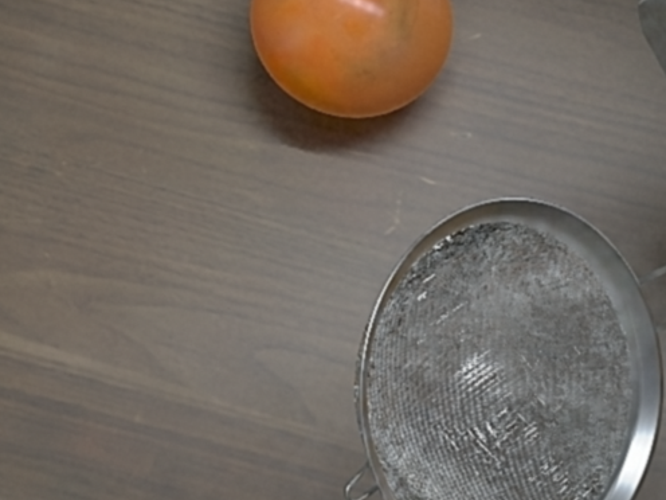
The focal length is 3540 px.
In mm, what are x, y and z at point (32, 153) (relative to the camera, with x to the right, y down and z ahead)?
(-125, -40, 1478)

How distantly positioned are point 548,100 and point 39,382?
240 millimetres

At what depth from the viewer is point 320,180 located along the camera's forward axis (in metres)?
1.467

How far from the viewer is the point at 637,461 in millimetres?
1320

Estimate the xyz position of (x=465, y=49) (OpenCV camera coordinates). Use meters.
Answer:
(0.055, -0.084, 1.477)

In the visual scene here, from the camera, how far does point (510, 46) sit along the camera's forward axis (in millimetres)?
1476

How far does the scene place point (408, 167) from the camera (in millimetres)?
1466

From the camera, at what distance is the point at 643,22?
1282mm

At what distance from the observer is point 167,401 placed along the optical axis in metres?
1.448

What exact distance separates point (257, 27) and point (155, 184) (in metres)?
0.087

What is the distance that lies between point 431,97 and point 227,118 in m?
0.085

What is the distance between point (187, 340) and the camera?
1.454 meters

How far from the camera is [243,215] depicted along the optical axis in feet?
4.808

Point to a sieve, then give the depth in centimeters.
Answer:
(641, 335), 132.2 centimeters

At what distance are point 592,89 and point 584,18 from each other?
3.1cm
